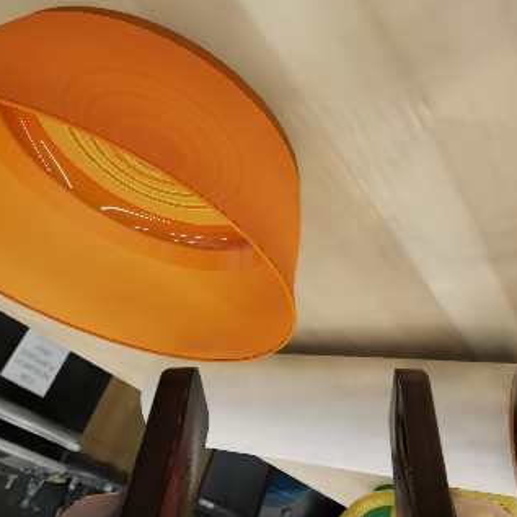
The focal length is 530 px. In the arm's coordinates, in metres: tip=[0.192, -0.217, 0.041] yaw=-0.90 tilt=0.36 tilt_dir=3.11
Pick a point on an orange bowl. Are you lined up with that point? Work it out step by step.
Orange bowl: pixel (150, 232)
Where the gripper would land: (360, 166)
Gap right in the image ≈ -0.078 m
Gap up in the image ≈ -0.050 m
Image right, in the arm's axes = (cos(yaw), sin(yaw)) = (cos(-0.90), sin(-0.90)) = (0.622, -0.783)
Image up, in the arm's axes = (-sin(yaw), cos(yaw)) = (0.783, 0.622)
Move = gap right * image right + gap up * image up = -0.078 * (0.622, -0.783) + (-0.050) * (0.783, 0.622) = (-0.088, 0.030) m
Target = tip + move = (0.192, -0.217) + (-0.088, 0.030) = (0.104, -0.187) m
Distance to move = sqrt((-0.088)^2 + 0.030^2) = 0.093 m
Lined up (within 0.02 m)? 0.093 >= 0.02, so no
